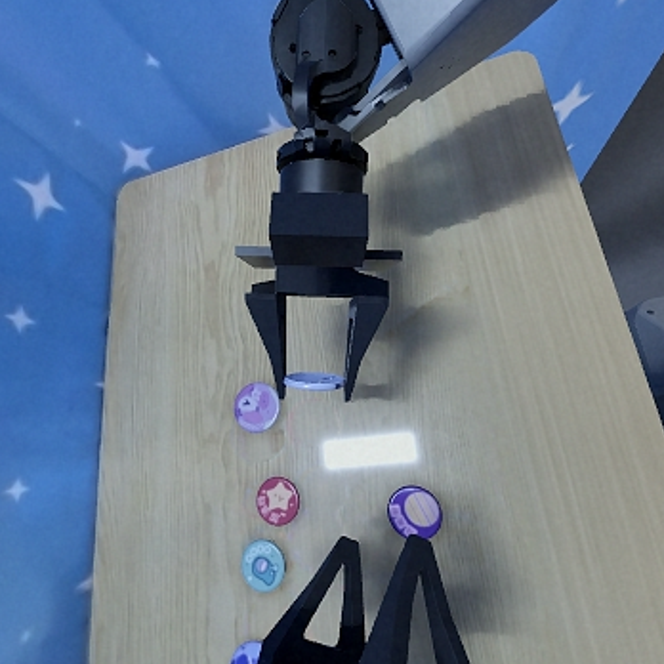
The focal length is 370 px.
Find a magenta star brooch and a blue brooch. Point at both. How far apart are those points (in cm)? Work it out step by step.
Magenta star brooch: pixel (275, 493), depth ~ 39.6 cm
Blue brooch: pixel (262, 554), depth ~ 38.6 cm
Difference across the image ~ 6.1 cm
Depth difference = 39.6 - 38.6 = 1.0 cm
Distance = sqrt(difference across the image**2 + depth difference**2) = sqrt(6.1**2 + 1.0**2) = 6.2 cm
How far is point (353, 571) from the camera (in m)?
0.240
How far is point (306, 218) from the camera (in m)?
0.156
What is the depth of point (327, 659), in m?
0.213
